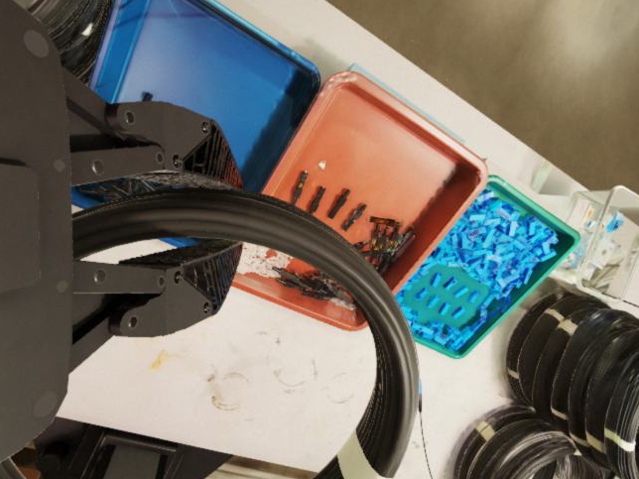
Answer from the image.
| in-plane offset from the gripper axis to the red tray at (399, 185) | 8.4 cm to the right and 4.2 cm up |
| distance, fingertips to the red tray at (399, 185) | 38.6 cm |
